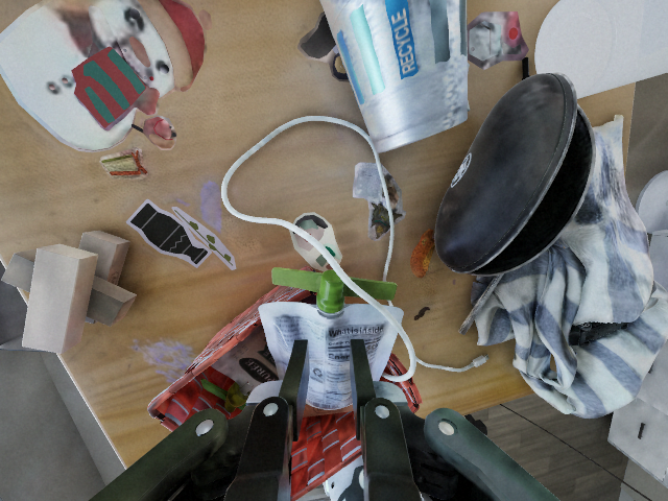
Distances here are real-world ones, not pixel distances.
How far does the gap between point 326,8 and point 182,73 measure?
118 millimetres

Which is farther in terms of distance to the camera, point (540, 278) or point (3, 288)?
point (3, 288)

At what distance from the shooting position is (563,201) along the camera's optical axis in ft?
0.63

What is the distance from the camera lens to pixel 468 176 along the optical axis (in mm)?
175

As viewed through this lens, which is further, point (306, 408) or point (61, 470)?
point (61, 470)

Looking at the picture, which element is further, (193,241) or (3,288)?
(3,288)

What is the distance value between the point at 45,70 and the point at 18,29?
2.6 centimetres

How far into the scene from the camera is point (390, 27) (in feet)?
0.40

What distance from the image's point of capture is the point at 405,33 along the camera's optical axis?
12.1 cm

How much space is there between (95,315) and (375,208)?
0.25m

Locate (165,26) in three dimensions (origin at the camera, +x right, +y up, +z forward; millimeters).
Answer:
(-124, 165, 165)

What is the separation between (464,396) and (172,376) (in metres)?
0.34

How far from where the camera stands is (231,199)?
197 millimetres

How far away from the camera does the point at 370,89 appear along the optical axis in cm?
14.5

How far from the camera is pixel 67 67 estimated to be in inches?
6.38

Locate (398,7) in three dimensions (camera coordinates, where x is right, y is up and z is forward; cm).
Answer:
(3.3, 12.6, 11.6)

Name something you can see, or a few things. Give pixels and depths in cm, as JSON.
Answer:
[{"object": "wooden plank", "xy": [102, 304], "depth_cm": 17.2}, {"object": "black oval container", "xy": [551, 151], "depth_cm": 14.0}, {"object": "white cable", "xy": [410, 349], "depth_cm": 13.2}, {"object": "wooden block", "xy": [55, 315], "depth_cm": 15.5}]

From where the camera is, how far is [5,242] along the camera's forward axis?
180 millimetres
